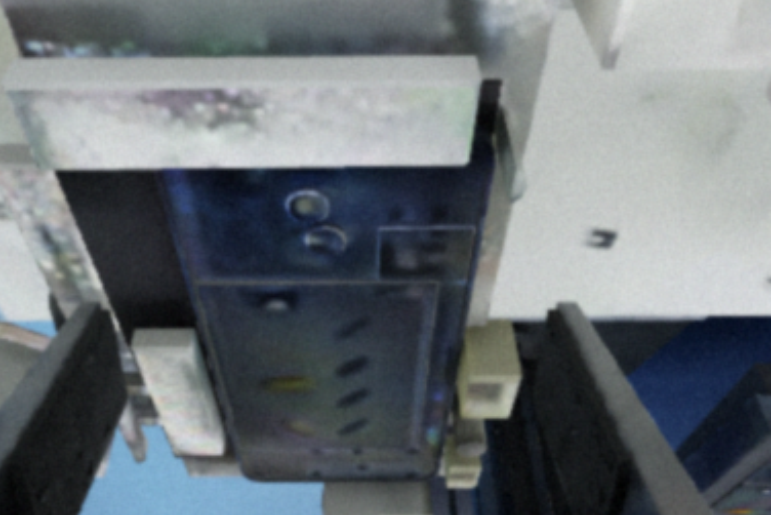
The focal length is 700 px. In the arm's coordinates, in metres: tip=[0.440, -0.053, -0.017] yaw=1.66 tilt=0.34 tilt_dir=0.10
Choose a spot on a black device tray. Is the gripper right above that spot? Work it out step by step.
Black device tray: pixel (757, 421)
Spot straight below the gripper: (332, 242)
Error right in the image: about 0.265 m
Error up in the image: about -0.275 m
Image right, in the arm's axes = (cos(yaw), sin(yaw)) = (cos(1.66), sin(1.66)) = (-0.089, 0.996)
Image up, in the arm's axes = (-sin(yaw), cos(yaw)) = (-0.996, -0.089)
Move = error right * image right + error up * image up = 0.265 * (-0.089, 0.996) + (-0.275) * (-0.996, -0.089) = (0.250, 0.288) m
New position = tip + move = (0.440, -0.053) + (0.250, 0.288) = (0.690, 0.235) m
Length of the move = sqrt(0.250^2 + 0.288^2) = 0.381 m
Lined up (within 0.02 m)? 0.381 >= 0.02, so no
